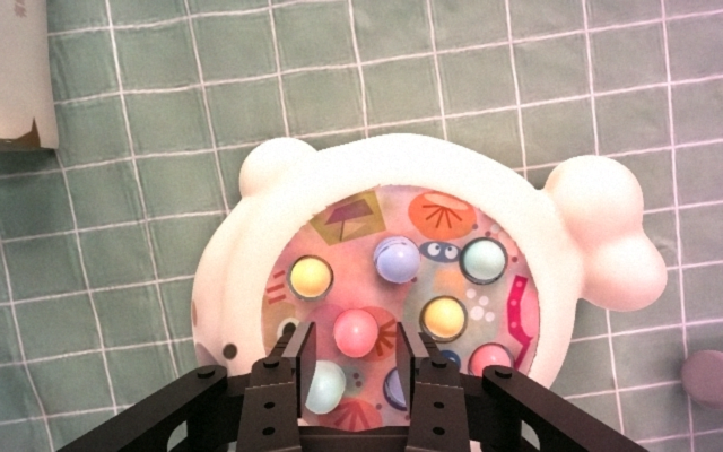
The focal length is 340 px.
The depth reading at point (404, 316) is 17 centimeters.
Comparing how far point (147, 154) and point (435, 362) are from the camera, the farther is point (147, 154).
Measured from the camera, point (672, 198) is 22 centimeters away.
